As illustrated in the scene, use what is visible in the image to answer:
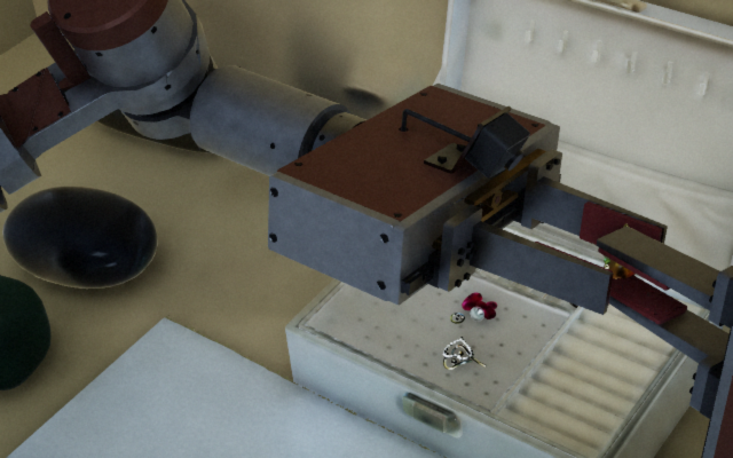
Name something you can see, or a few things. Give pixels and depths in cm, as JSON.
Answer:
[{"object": "rhinestone heart earring", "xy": [452, 355], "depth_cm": 85.6}]

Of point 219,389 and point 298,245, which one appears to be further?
point 219,389

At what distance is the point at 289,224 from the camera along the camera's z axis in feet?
2.28

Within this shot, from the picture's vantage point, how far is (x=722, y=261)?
0.90 meters

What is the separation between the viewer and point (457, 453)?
856 mm

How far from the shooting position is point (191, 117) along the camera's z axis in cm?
78.1

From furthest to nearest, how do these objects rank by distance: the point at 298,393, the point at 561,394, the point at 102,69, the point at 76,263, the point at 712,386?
the point at 76,263
the point at 298,393
the point at 561,394
the point at 102,69
the point at 712,386

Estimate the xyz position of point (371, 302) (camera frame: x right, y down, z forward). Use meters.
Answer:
(0.003, 0.049, 0.906)

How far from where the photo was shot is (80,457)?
0.89 m

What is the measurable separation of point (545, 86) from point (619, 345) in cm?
18.7

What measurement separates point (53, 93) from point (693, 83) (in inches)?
15.51

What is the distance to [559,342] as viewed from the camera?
2.847ft

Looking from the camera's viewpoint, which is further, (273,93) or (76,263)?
(76,263)

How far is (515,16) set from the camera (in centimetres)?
92.6

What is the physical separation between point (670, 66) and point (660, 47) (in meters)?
0.01

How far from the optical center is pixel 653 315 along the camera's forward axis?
65.1 cm

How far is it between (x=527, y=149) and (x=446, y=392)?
0.18 metres

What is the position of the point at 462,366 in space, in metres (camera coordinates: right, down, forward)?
(0.060, 0.086, 0.856)
